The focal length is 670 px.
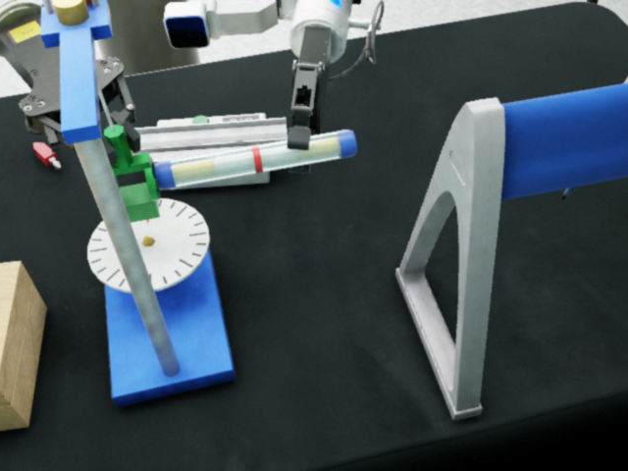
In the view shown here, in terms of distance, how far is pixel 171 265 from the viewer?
0.601 metres

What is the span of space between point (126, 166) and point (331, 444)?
11.32 inches

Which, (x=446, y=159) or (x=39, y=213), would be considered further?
(x=39, y=213)

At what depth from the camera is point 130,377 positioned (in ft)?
1.929

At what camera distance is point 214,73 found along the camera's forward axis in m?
0.914

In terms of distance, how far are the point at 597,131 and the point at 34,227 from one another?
1.895 ft

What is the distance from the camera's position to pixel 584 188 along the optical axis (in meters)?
0.755

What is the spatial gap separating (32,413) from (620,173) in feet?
1.713

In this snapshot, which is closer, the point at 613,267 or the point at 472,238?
the point at 472,238

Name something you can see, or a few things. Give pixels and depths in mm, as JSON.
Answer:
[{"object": "clear tube", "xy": [324, 145], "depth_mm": 569}, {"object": "stand", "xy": [143, 364], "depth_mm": 596}]

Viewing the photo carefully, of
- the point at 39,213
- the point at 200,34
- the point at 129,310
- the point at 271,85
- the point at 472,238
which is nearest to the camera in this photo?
the point at 472,238

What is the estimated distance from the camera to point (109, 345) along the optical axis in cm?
61.0

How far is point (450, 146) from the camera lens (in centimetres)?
47.0

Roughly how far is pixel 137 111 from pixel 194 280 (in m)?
0.312

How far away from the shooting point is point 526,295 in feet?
2.171

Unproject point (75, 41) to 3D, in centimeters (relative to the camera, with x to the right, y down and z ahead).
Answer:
(-15.3, -12.4, 42.6)

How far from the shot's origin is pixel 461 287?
1.639ft

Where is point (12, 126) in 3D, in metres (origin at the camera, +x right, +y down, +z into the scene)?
(-0.386, -0.140, 0.850)
